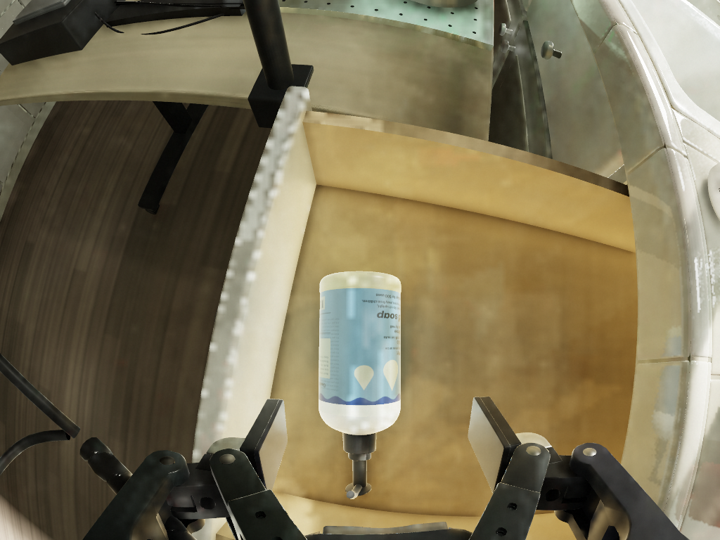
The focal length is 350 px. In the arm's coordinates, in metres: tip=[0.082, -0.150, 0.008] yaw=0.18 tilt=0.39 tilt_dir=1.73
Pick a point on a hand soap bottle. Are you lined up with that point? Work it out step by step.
Hand soap bottle: pixel (369, 319)
Going straight down, the gripper lands at: (368, 389)
Gap right in the picture ≈ 0.001 m
Gap up in the picture ≈ 0.052 m
Picture right, in the arm's axes = (cos(yaw), sin(yaw)) = (cos(0.18), sin(0.18)) = (0.984, 0.179)
Picture up, in the arm's axes = (-sin(yaw), cos(yaw)) = (-0.179, 0.984)
Move = gap right × picture right + gap up × picture up = 0.001 × (0.984, 0.179) + 0.052 × (-0.179, 0.984) = (-0.008, 0.051) m
Target = tip + move = (0.082, -0.150) + (-0.008, 0.051) = (0.074, -0.099) m
Distance to move = √((-0.008)² + 0.051²) = 0.052 m
Lined up (within 0.02 m)? 0.052 ≥ 0.02, so no
